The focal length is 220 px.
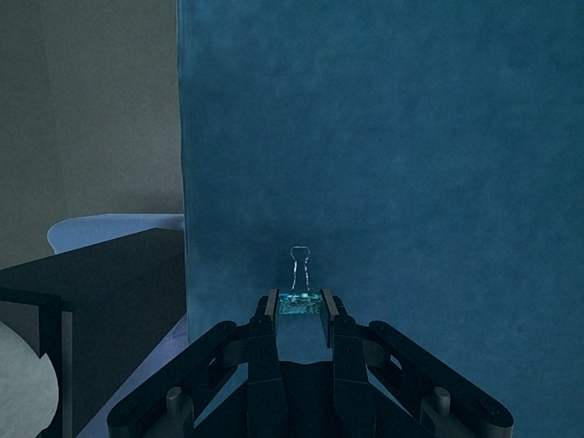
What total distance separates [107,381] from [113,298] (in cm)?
10.1

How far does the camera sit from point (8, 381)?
0.558 ft

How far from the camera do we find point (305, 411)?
7.3 centimetres

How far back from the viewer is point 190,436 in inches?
2.61

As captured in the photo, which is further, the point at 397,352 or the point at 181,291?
the point at 181,291

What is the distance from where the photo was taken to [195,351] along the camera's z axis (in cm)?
9.9

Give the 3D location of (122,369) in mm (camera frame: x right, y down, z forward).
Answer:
(-216, 192, 279)

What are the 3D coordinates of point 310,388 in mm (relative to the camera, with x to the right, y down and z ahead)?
(7, 63, 82)

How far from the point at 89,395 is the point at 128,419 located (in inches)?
10.32

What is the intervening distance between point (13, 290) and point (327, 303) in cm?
27.7

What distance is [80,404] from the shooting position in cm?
22.4

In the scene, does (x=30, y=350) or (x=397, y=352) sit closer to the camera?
(x=397, y=352)

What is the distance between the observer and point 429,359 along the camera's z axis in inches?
3.72

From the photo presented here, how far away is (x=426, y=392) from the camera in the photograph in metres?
0.087

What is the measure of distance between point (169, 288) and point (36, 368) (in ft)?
0.608

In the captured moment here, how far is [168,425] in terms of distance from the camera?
0.075 meters

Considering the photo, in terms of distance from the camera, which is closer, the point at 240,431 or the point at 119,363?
the point at 240,431
